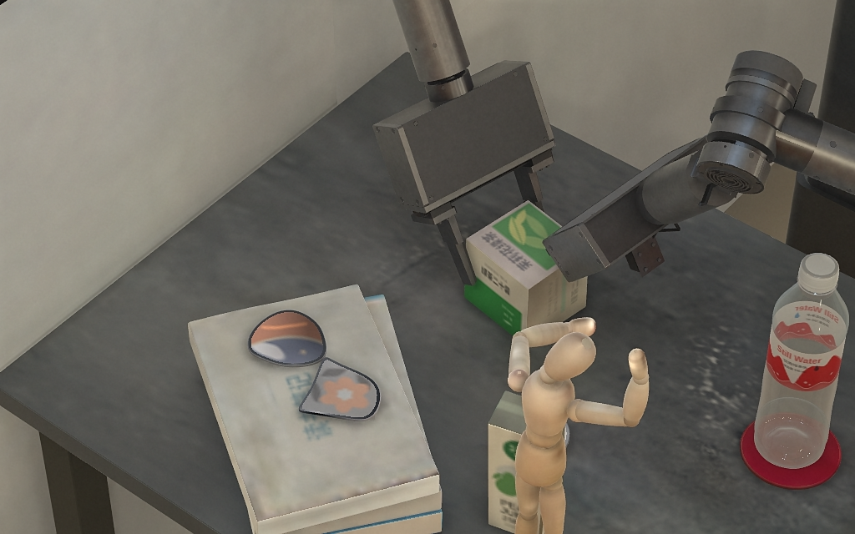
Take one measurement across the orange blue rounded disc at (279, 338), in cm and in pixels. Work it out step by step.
Actual span ≈ 6.5 cm
Edge pixels: (248, 338), (324, 338)
Apparent span = 324 - 248 = 76 px
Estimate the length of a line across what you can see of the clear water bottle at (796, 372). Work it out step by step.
Actual span ≈ 6.1 cm
Edge pixels: (764, 367), (838, 379)
Apparent span = sqrt((838 - 764)^2 + (379 - 367)^2) = 75 px
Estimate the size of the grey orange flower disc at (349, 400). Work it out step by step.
Actual span ≈ 6.0 cm
Edge pixels: (312, 383), (375, 412)
Apparent span = sqrt((375 - 312)^2 + (412 - 383)^2) = 69 px
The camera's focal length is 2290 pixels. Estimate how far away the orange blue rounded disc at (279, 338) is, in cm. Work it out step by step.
Distance from the camera = focal length * actual span / apparent span = 2290 * 6.5 / 76 = 195.9 cm
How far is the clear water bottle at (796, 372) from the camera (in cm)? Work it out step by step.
Distance from the camera = focal length * actual span / apparent span = 2290 * 6.1 / 75 = 186.3 cm
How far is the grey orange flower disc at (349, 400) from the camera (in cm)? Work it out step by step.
Distance from the camera = focal length * actual span / apparent span = 2290 * 6.0 / 69 = 199.1 cm
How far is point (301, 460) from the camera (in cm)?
186.5
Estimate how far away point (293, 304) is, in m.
2.00
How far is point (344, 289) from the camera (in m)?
2.01
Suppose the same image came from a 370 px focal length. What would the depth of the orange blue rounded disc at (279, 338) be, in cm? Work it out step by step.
Distance from the camera = focal length * actual span / apparent span = 370 * 6.5 / 76 = 31.6 cm
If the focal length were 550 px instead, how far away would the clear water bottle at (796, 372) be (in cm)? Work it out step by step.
Distance from the camera = focal length * actual span / apparent span = 550 * 6.1 / 75 = 44.7 cm
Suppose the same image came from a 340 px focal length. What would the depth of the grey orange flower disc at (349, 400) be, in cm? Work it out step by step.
Distance from the camera = focal length * actual span / apparent span = 340 * 6.0 / 69 = 29.6 cm
